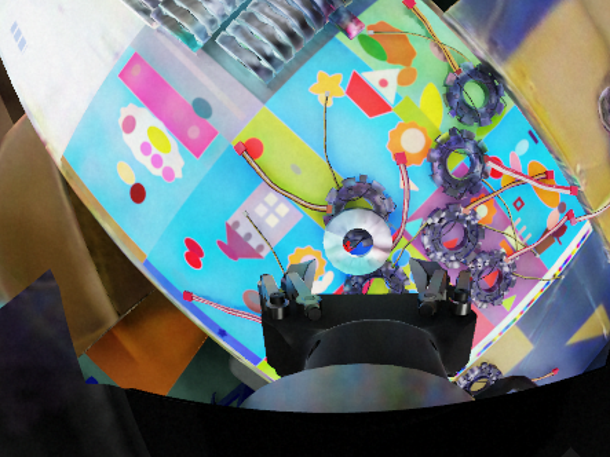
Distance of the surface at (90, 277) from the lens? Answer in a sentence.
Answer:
The distance from the camera to the surface at (90, 277) is 47.5 cm.
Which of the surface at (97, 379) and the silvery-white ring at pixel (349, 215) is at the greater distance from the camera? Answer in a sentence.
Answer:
Of the surface at (97, 379) and the silvery-white ring at pixel (349, 215), the more remote from the camera is the surface at (97, 379).
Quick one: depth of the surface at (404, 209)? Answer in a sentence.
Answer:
From where the picture was taken, the surface at (404, 209) is about 26.7 cm away.
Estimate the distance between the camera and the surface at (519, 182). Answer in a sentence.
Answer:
Seen from the camera, the surface at (519, 182) lies at a depth of 25.2 cm.
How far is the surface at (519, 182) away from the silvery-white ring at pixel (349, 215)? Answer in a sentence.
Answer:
In the real scene, the surface at (519, 182) and the silvery-white ring at pixel (349, 215) are separated by 17.5 cm, point to point.
